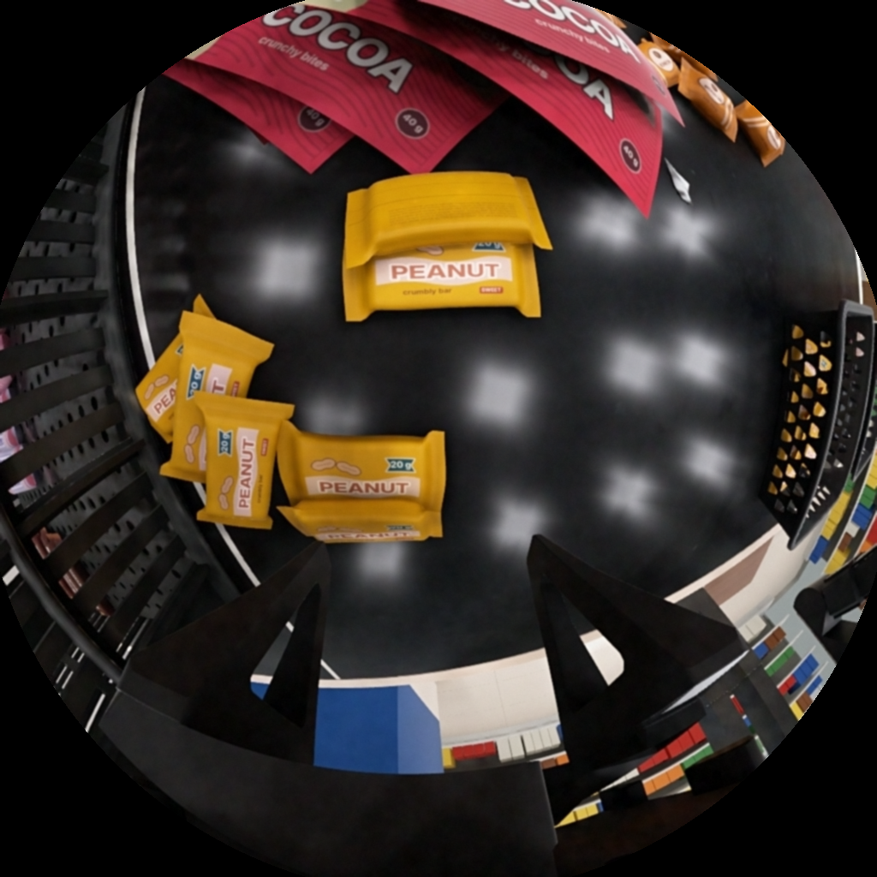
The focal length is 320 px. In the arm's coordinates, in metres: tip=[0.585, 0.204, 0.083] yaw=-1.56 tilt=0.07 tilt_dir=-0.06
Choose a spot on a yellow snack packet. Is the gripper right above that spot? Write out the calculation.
Yellow snack packet: at (411, 526)
Going straight down, the gripper lands at: (426, 516)
Error right in the image ≈ -0.007 m
Error up in the image ≈ -0.006 m
Image right, in the arm's axes = (cos(yaw), sin(yaw)) = (cos(-1.56), sin(-1.56)) = (0.011, -1.000)
Image up, in the arm's axes = (-sin(yaw), cos(yaw)) = (1.000, 0.011)
Move = error right × image right + error up × image up = -0.007 × (0.011, -1.000) + (-0.006) × (1.000, 0.011) = (-0.006, 0.007) m
New position = tip + move = (0.585, 0.204) + (-0.006, 0.007) = (0.579, 0.211) m
Distance to move = √((-0.006)² + 0.007²) = 0.009 m
Lined up (within 0.02 m)? 0.009 < 0.02, so yes
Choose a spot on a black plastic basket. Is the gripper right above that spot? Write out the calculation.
Black plastic basket: at (771, 501)
Going straight down, the gripper lands at: (426, 516)
Error right in the image ≈ 0.294 m
Error up in the image ≈ -0.032 m (measured in the arm's xy plane; from this camera angle, the point appears above the landing spot)
Image right, in the arm's axes = (cos(yaw), sin(yaw)) = (cos(-1.56), sin(-1.56)) = (0.011, -1.000)
Image up, in the arm's axes = (-sin(yaw), cos(yaw)) = (1.000, 0.011)
Move = error right × image right + error up × image up = 0.294 × (0.011, -1.000) + (-0.032) × (1.000, 0.011) = (-0.029, -0.294) m
New position = tip + move = (0.585, 0.204) + (-0.029, -0.294) = (0.556, -0.090) m
Distance to move = √((-0.029)² + (-0.294)²) = 0.295 m
Lined up (within 0.02 m)? 0.295 ≥ 0.02, so no
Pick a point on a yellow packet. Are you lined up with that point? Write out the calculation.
Yellow packet: at (240, 420)
Going straight down, the gripper lands at: (426, 516)
Error right in the image ≈ -0.078 m
Error up in the image ≈ 0.041 m
Image right, in the arm's axes = (cos(yaw), sin(yaw)) = (cos(-1.56), sin(-1.56)) = (0.011, -1.000)
Image up, in the arm's axes = (-sin(yaw), cos(yaw)) = (1.000, 0.011)
Move = error right × image right + error up × image up = -0.078 × (0.011, -1.000) + 0.041 × (1.000, 0.011) = (0.040, 0.078) m
New position = tip + move = (0.585, 0.204) + (0.040, 0.078) = (0.625, 0.282) m
Distance to move = √(0.040² + 0.078²) = 0.088 m
Lined up (within 0.02 m)? 0.088 ≥ 0.02, so no
